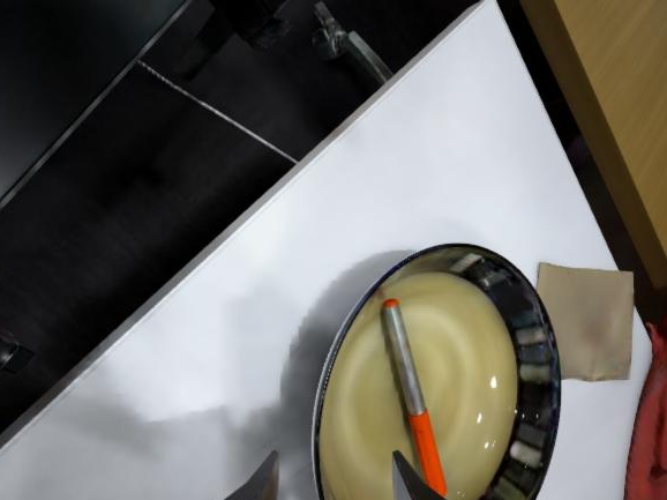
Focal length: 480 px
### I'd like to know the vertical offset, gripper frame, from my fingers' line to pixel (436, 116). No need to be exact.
up by 0.18 m

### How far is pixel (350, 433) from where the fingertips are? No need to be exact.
0.11 m

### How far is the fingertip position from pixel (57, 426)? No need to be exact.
0.13 m

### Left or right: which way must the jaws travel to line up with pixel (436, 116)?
right

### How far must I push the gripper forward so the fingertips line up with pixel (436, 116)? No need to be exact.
0.17 m

